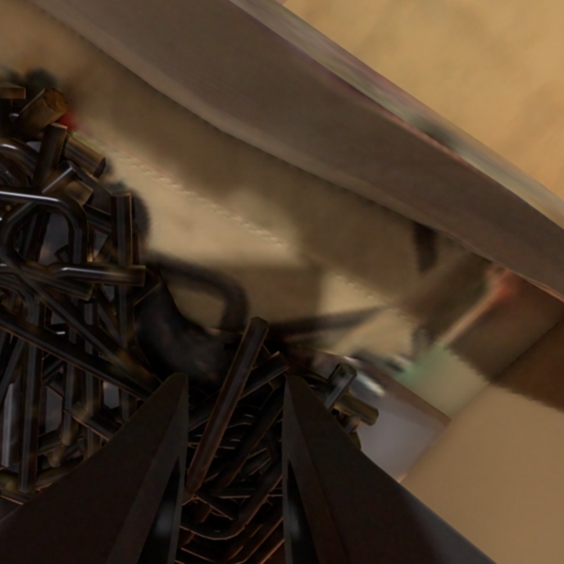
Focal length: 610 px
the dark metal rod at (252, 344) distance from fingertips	0.015 metres.
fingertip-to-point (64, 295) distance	0.044 metres.
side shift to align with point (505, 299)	Right: 0.059 metres.
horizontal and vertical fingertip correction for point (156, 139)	Left: 0.017 metres and up: 0.041 metres.
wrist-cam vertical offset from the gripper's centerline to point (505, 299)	Up: 0.006 metres.
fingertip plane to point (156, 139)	0.032 metres.
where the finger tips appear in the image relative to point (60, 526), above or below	Above.
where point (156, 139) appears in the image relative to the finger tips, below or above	Above.
